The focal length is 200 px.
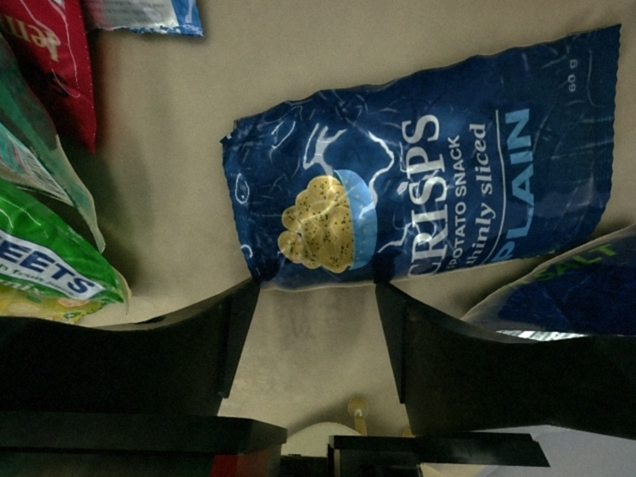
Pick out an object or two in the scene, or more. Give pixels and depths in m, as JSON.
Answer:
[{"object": "blue potato chip bag", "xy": [475, 194], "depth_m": 0.098}]

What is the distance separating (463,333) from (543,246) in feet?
0.321

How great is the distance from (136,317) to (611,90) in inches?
13.37

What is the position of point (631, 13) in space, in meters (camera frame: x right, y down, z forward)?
(0.145, -0.104, 0.092)

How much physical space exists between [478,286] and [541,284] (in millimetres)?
39

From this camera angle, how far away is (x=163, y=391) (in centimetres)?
6.6

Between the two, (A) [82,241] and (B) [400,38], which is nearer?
(B) [400,38]

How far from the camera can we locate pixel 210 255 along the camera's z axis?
151mm

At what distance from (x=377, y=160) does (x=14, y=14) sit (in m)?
0.158

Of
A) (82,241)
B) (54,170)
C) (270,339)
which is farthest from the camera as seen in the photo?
(270,339)

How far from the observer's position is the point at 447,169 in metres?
0.097

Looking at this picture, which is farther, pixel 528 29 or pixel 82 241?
pixel 82 241

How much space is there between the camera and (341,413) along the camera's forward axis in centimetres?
25.4

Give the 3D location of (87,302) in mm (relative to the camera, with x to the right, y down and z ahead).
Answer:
(-184, 51, 167)

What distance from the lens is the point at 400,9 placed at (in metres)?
0.092

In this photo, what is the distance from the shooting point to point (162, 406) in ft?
0.215

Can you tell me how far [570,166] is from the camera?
98mm

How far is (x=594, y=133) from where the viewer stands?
3.92 inches
